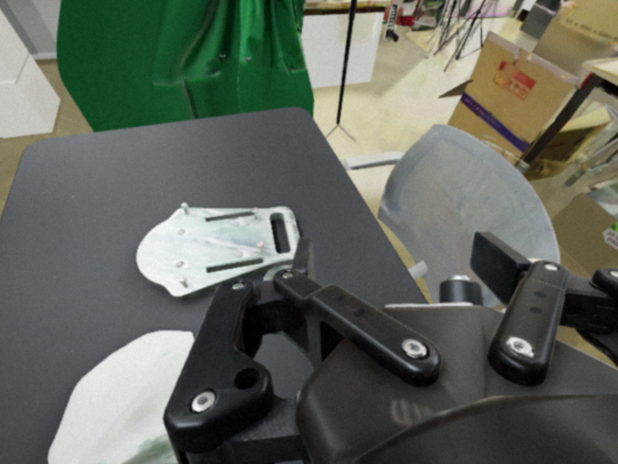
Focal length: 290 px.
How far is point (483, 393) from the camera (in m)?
0.07
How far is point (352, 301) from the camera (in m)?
0.09
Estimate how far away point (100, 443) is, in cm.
29.0
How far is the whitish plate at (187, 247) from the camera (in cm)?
49.9
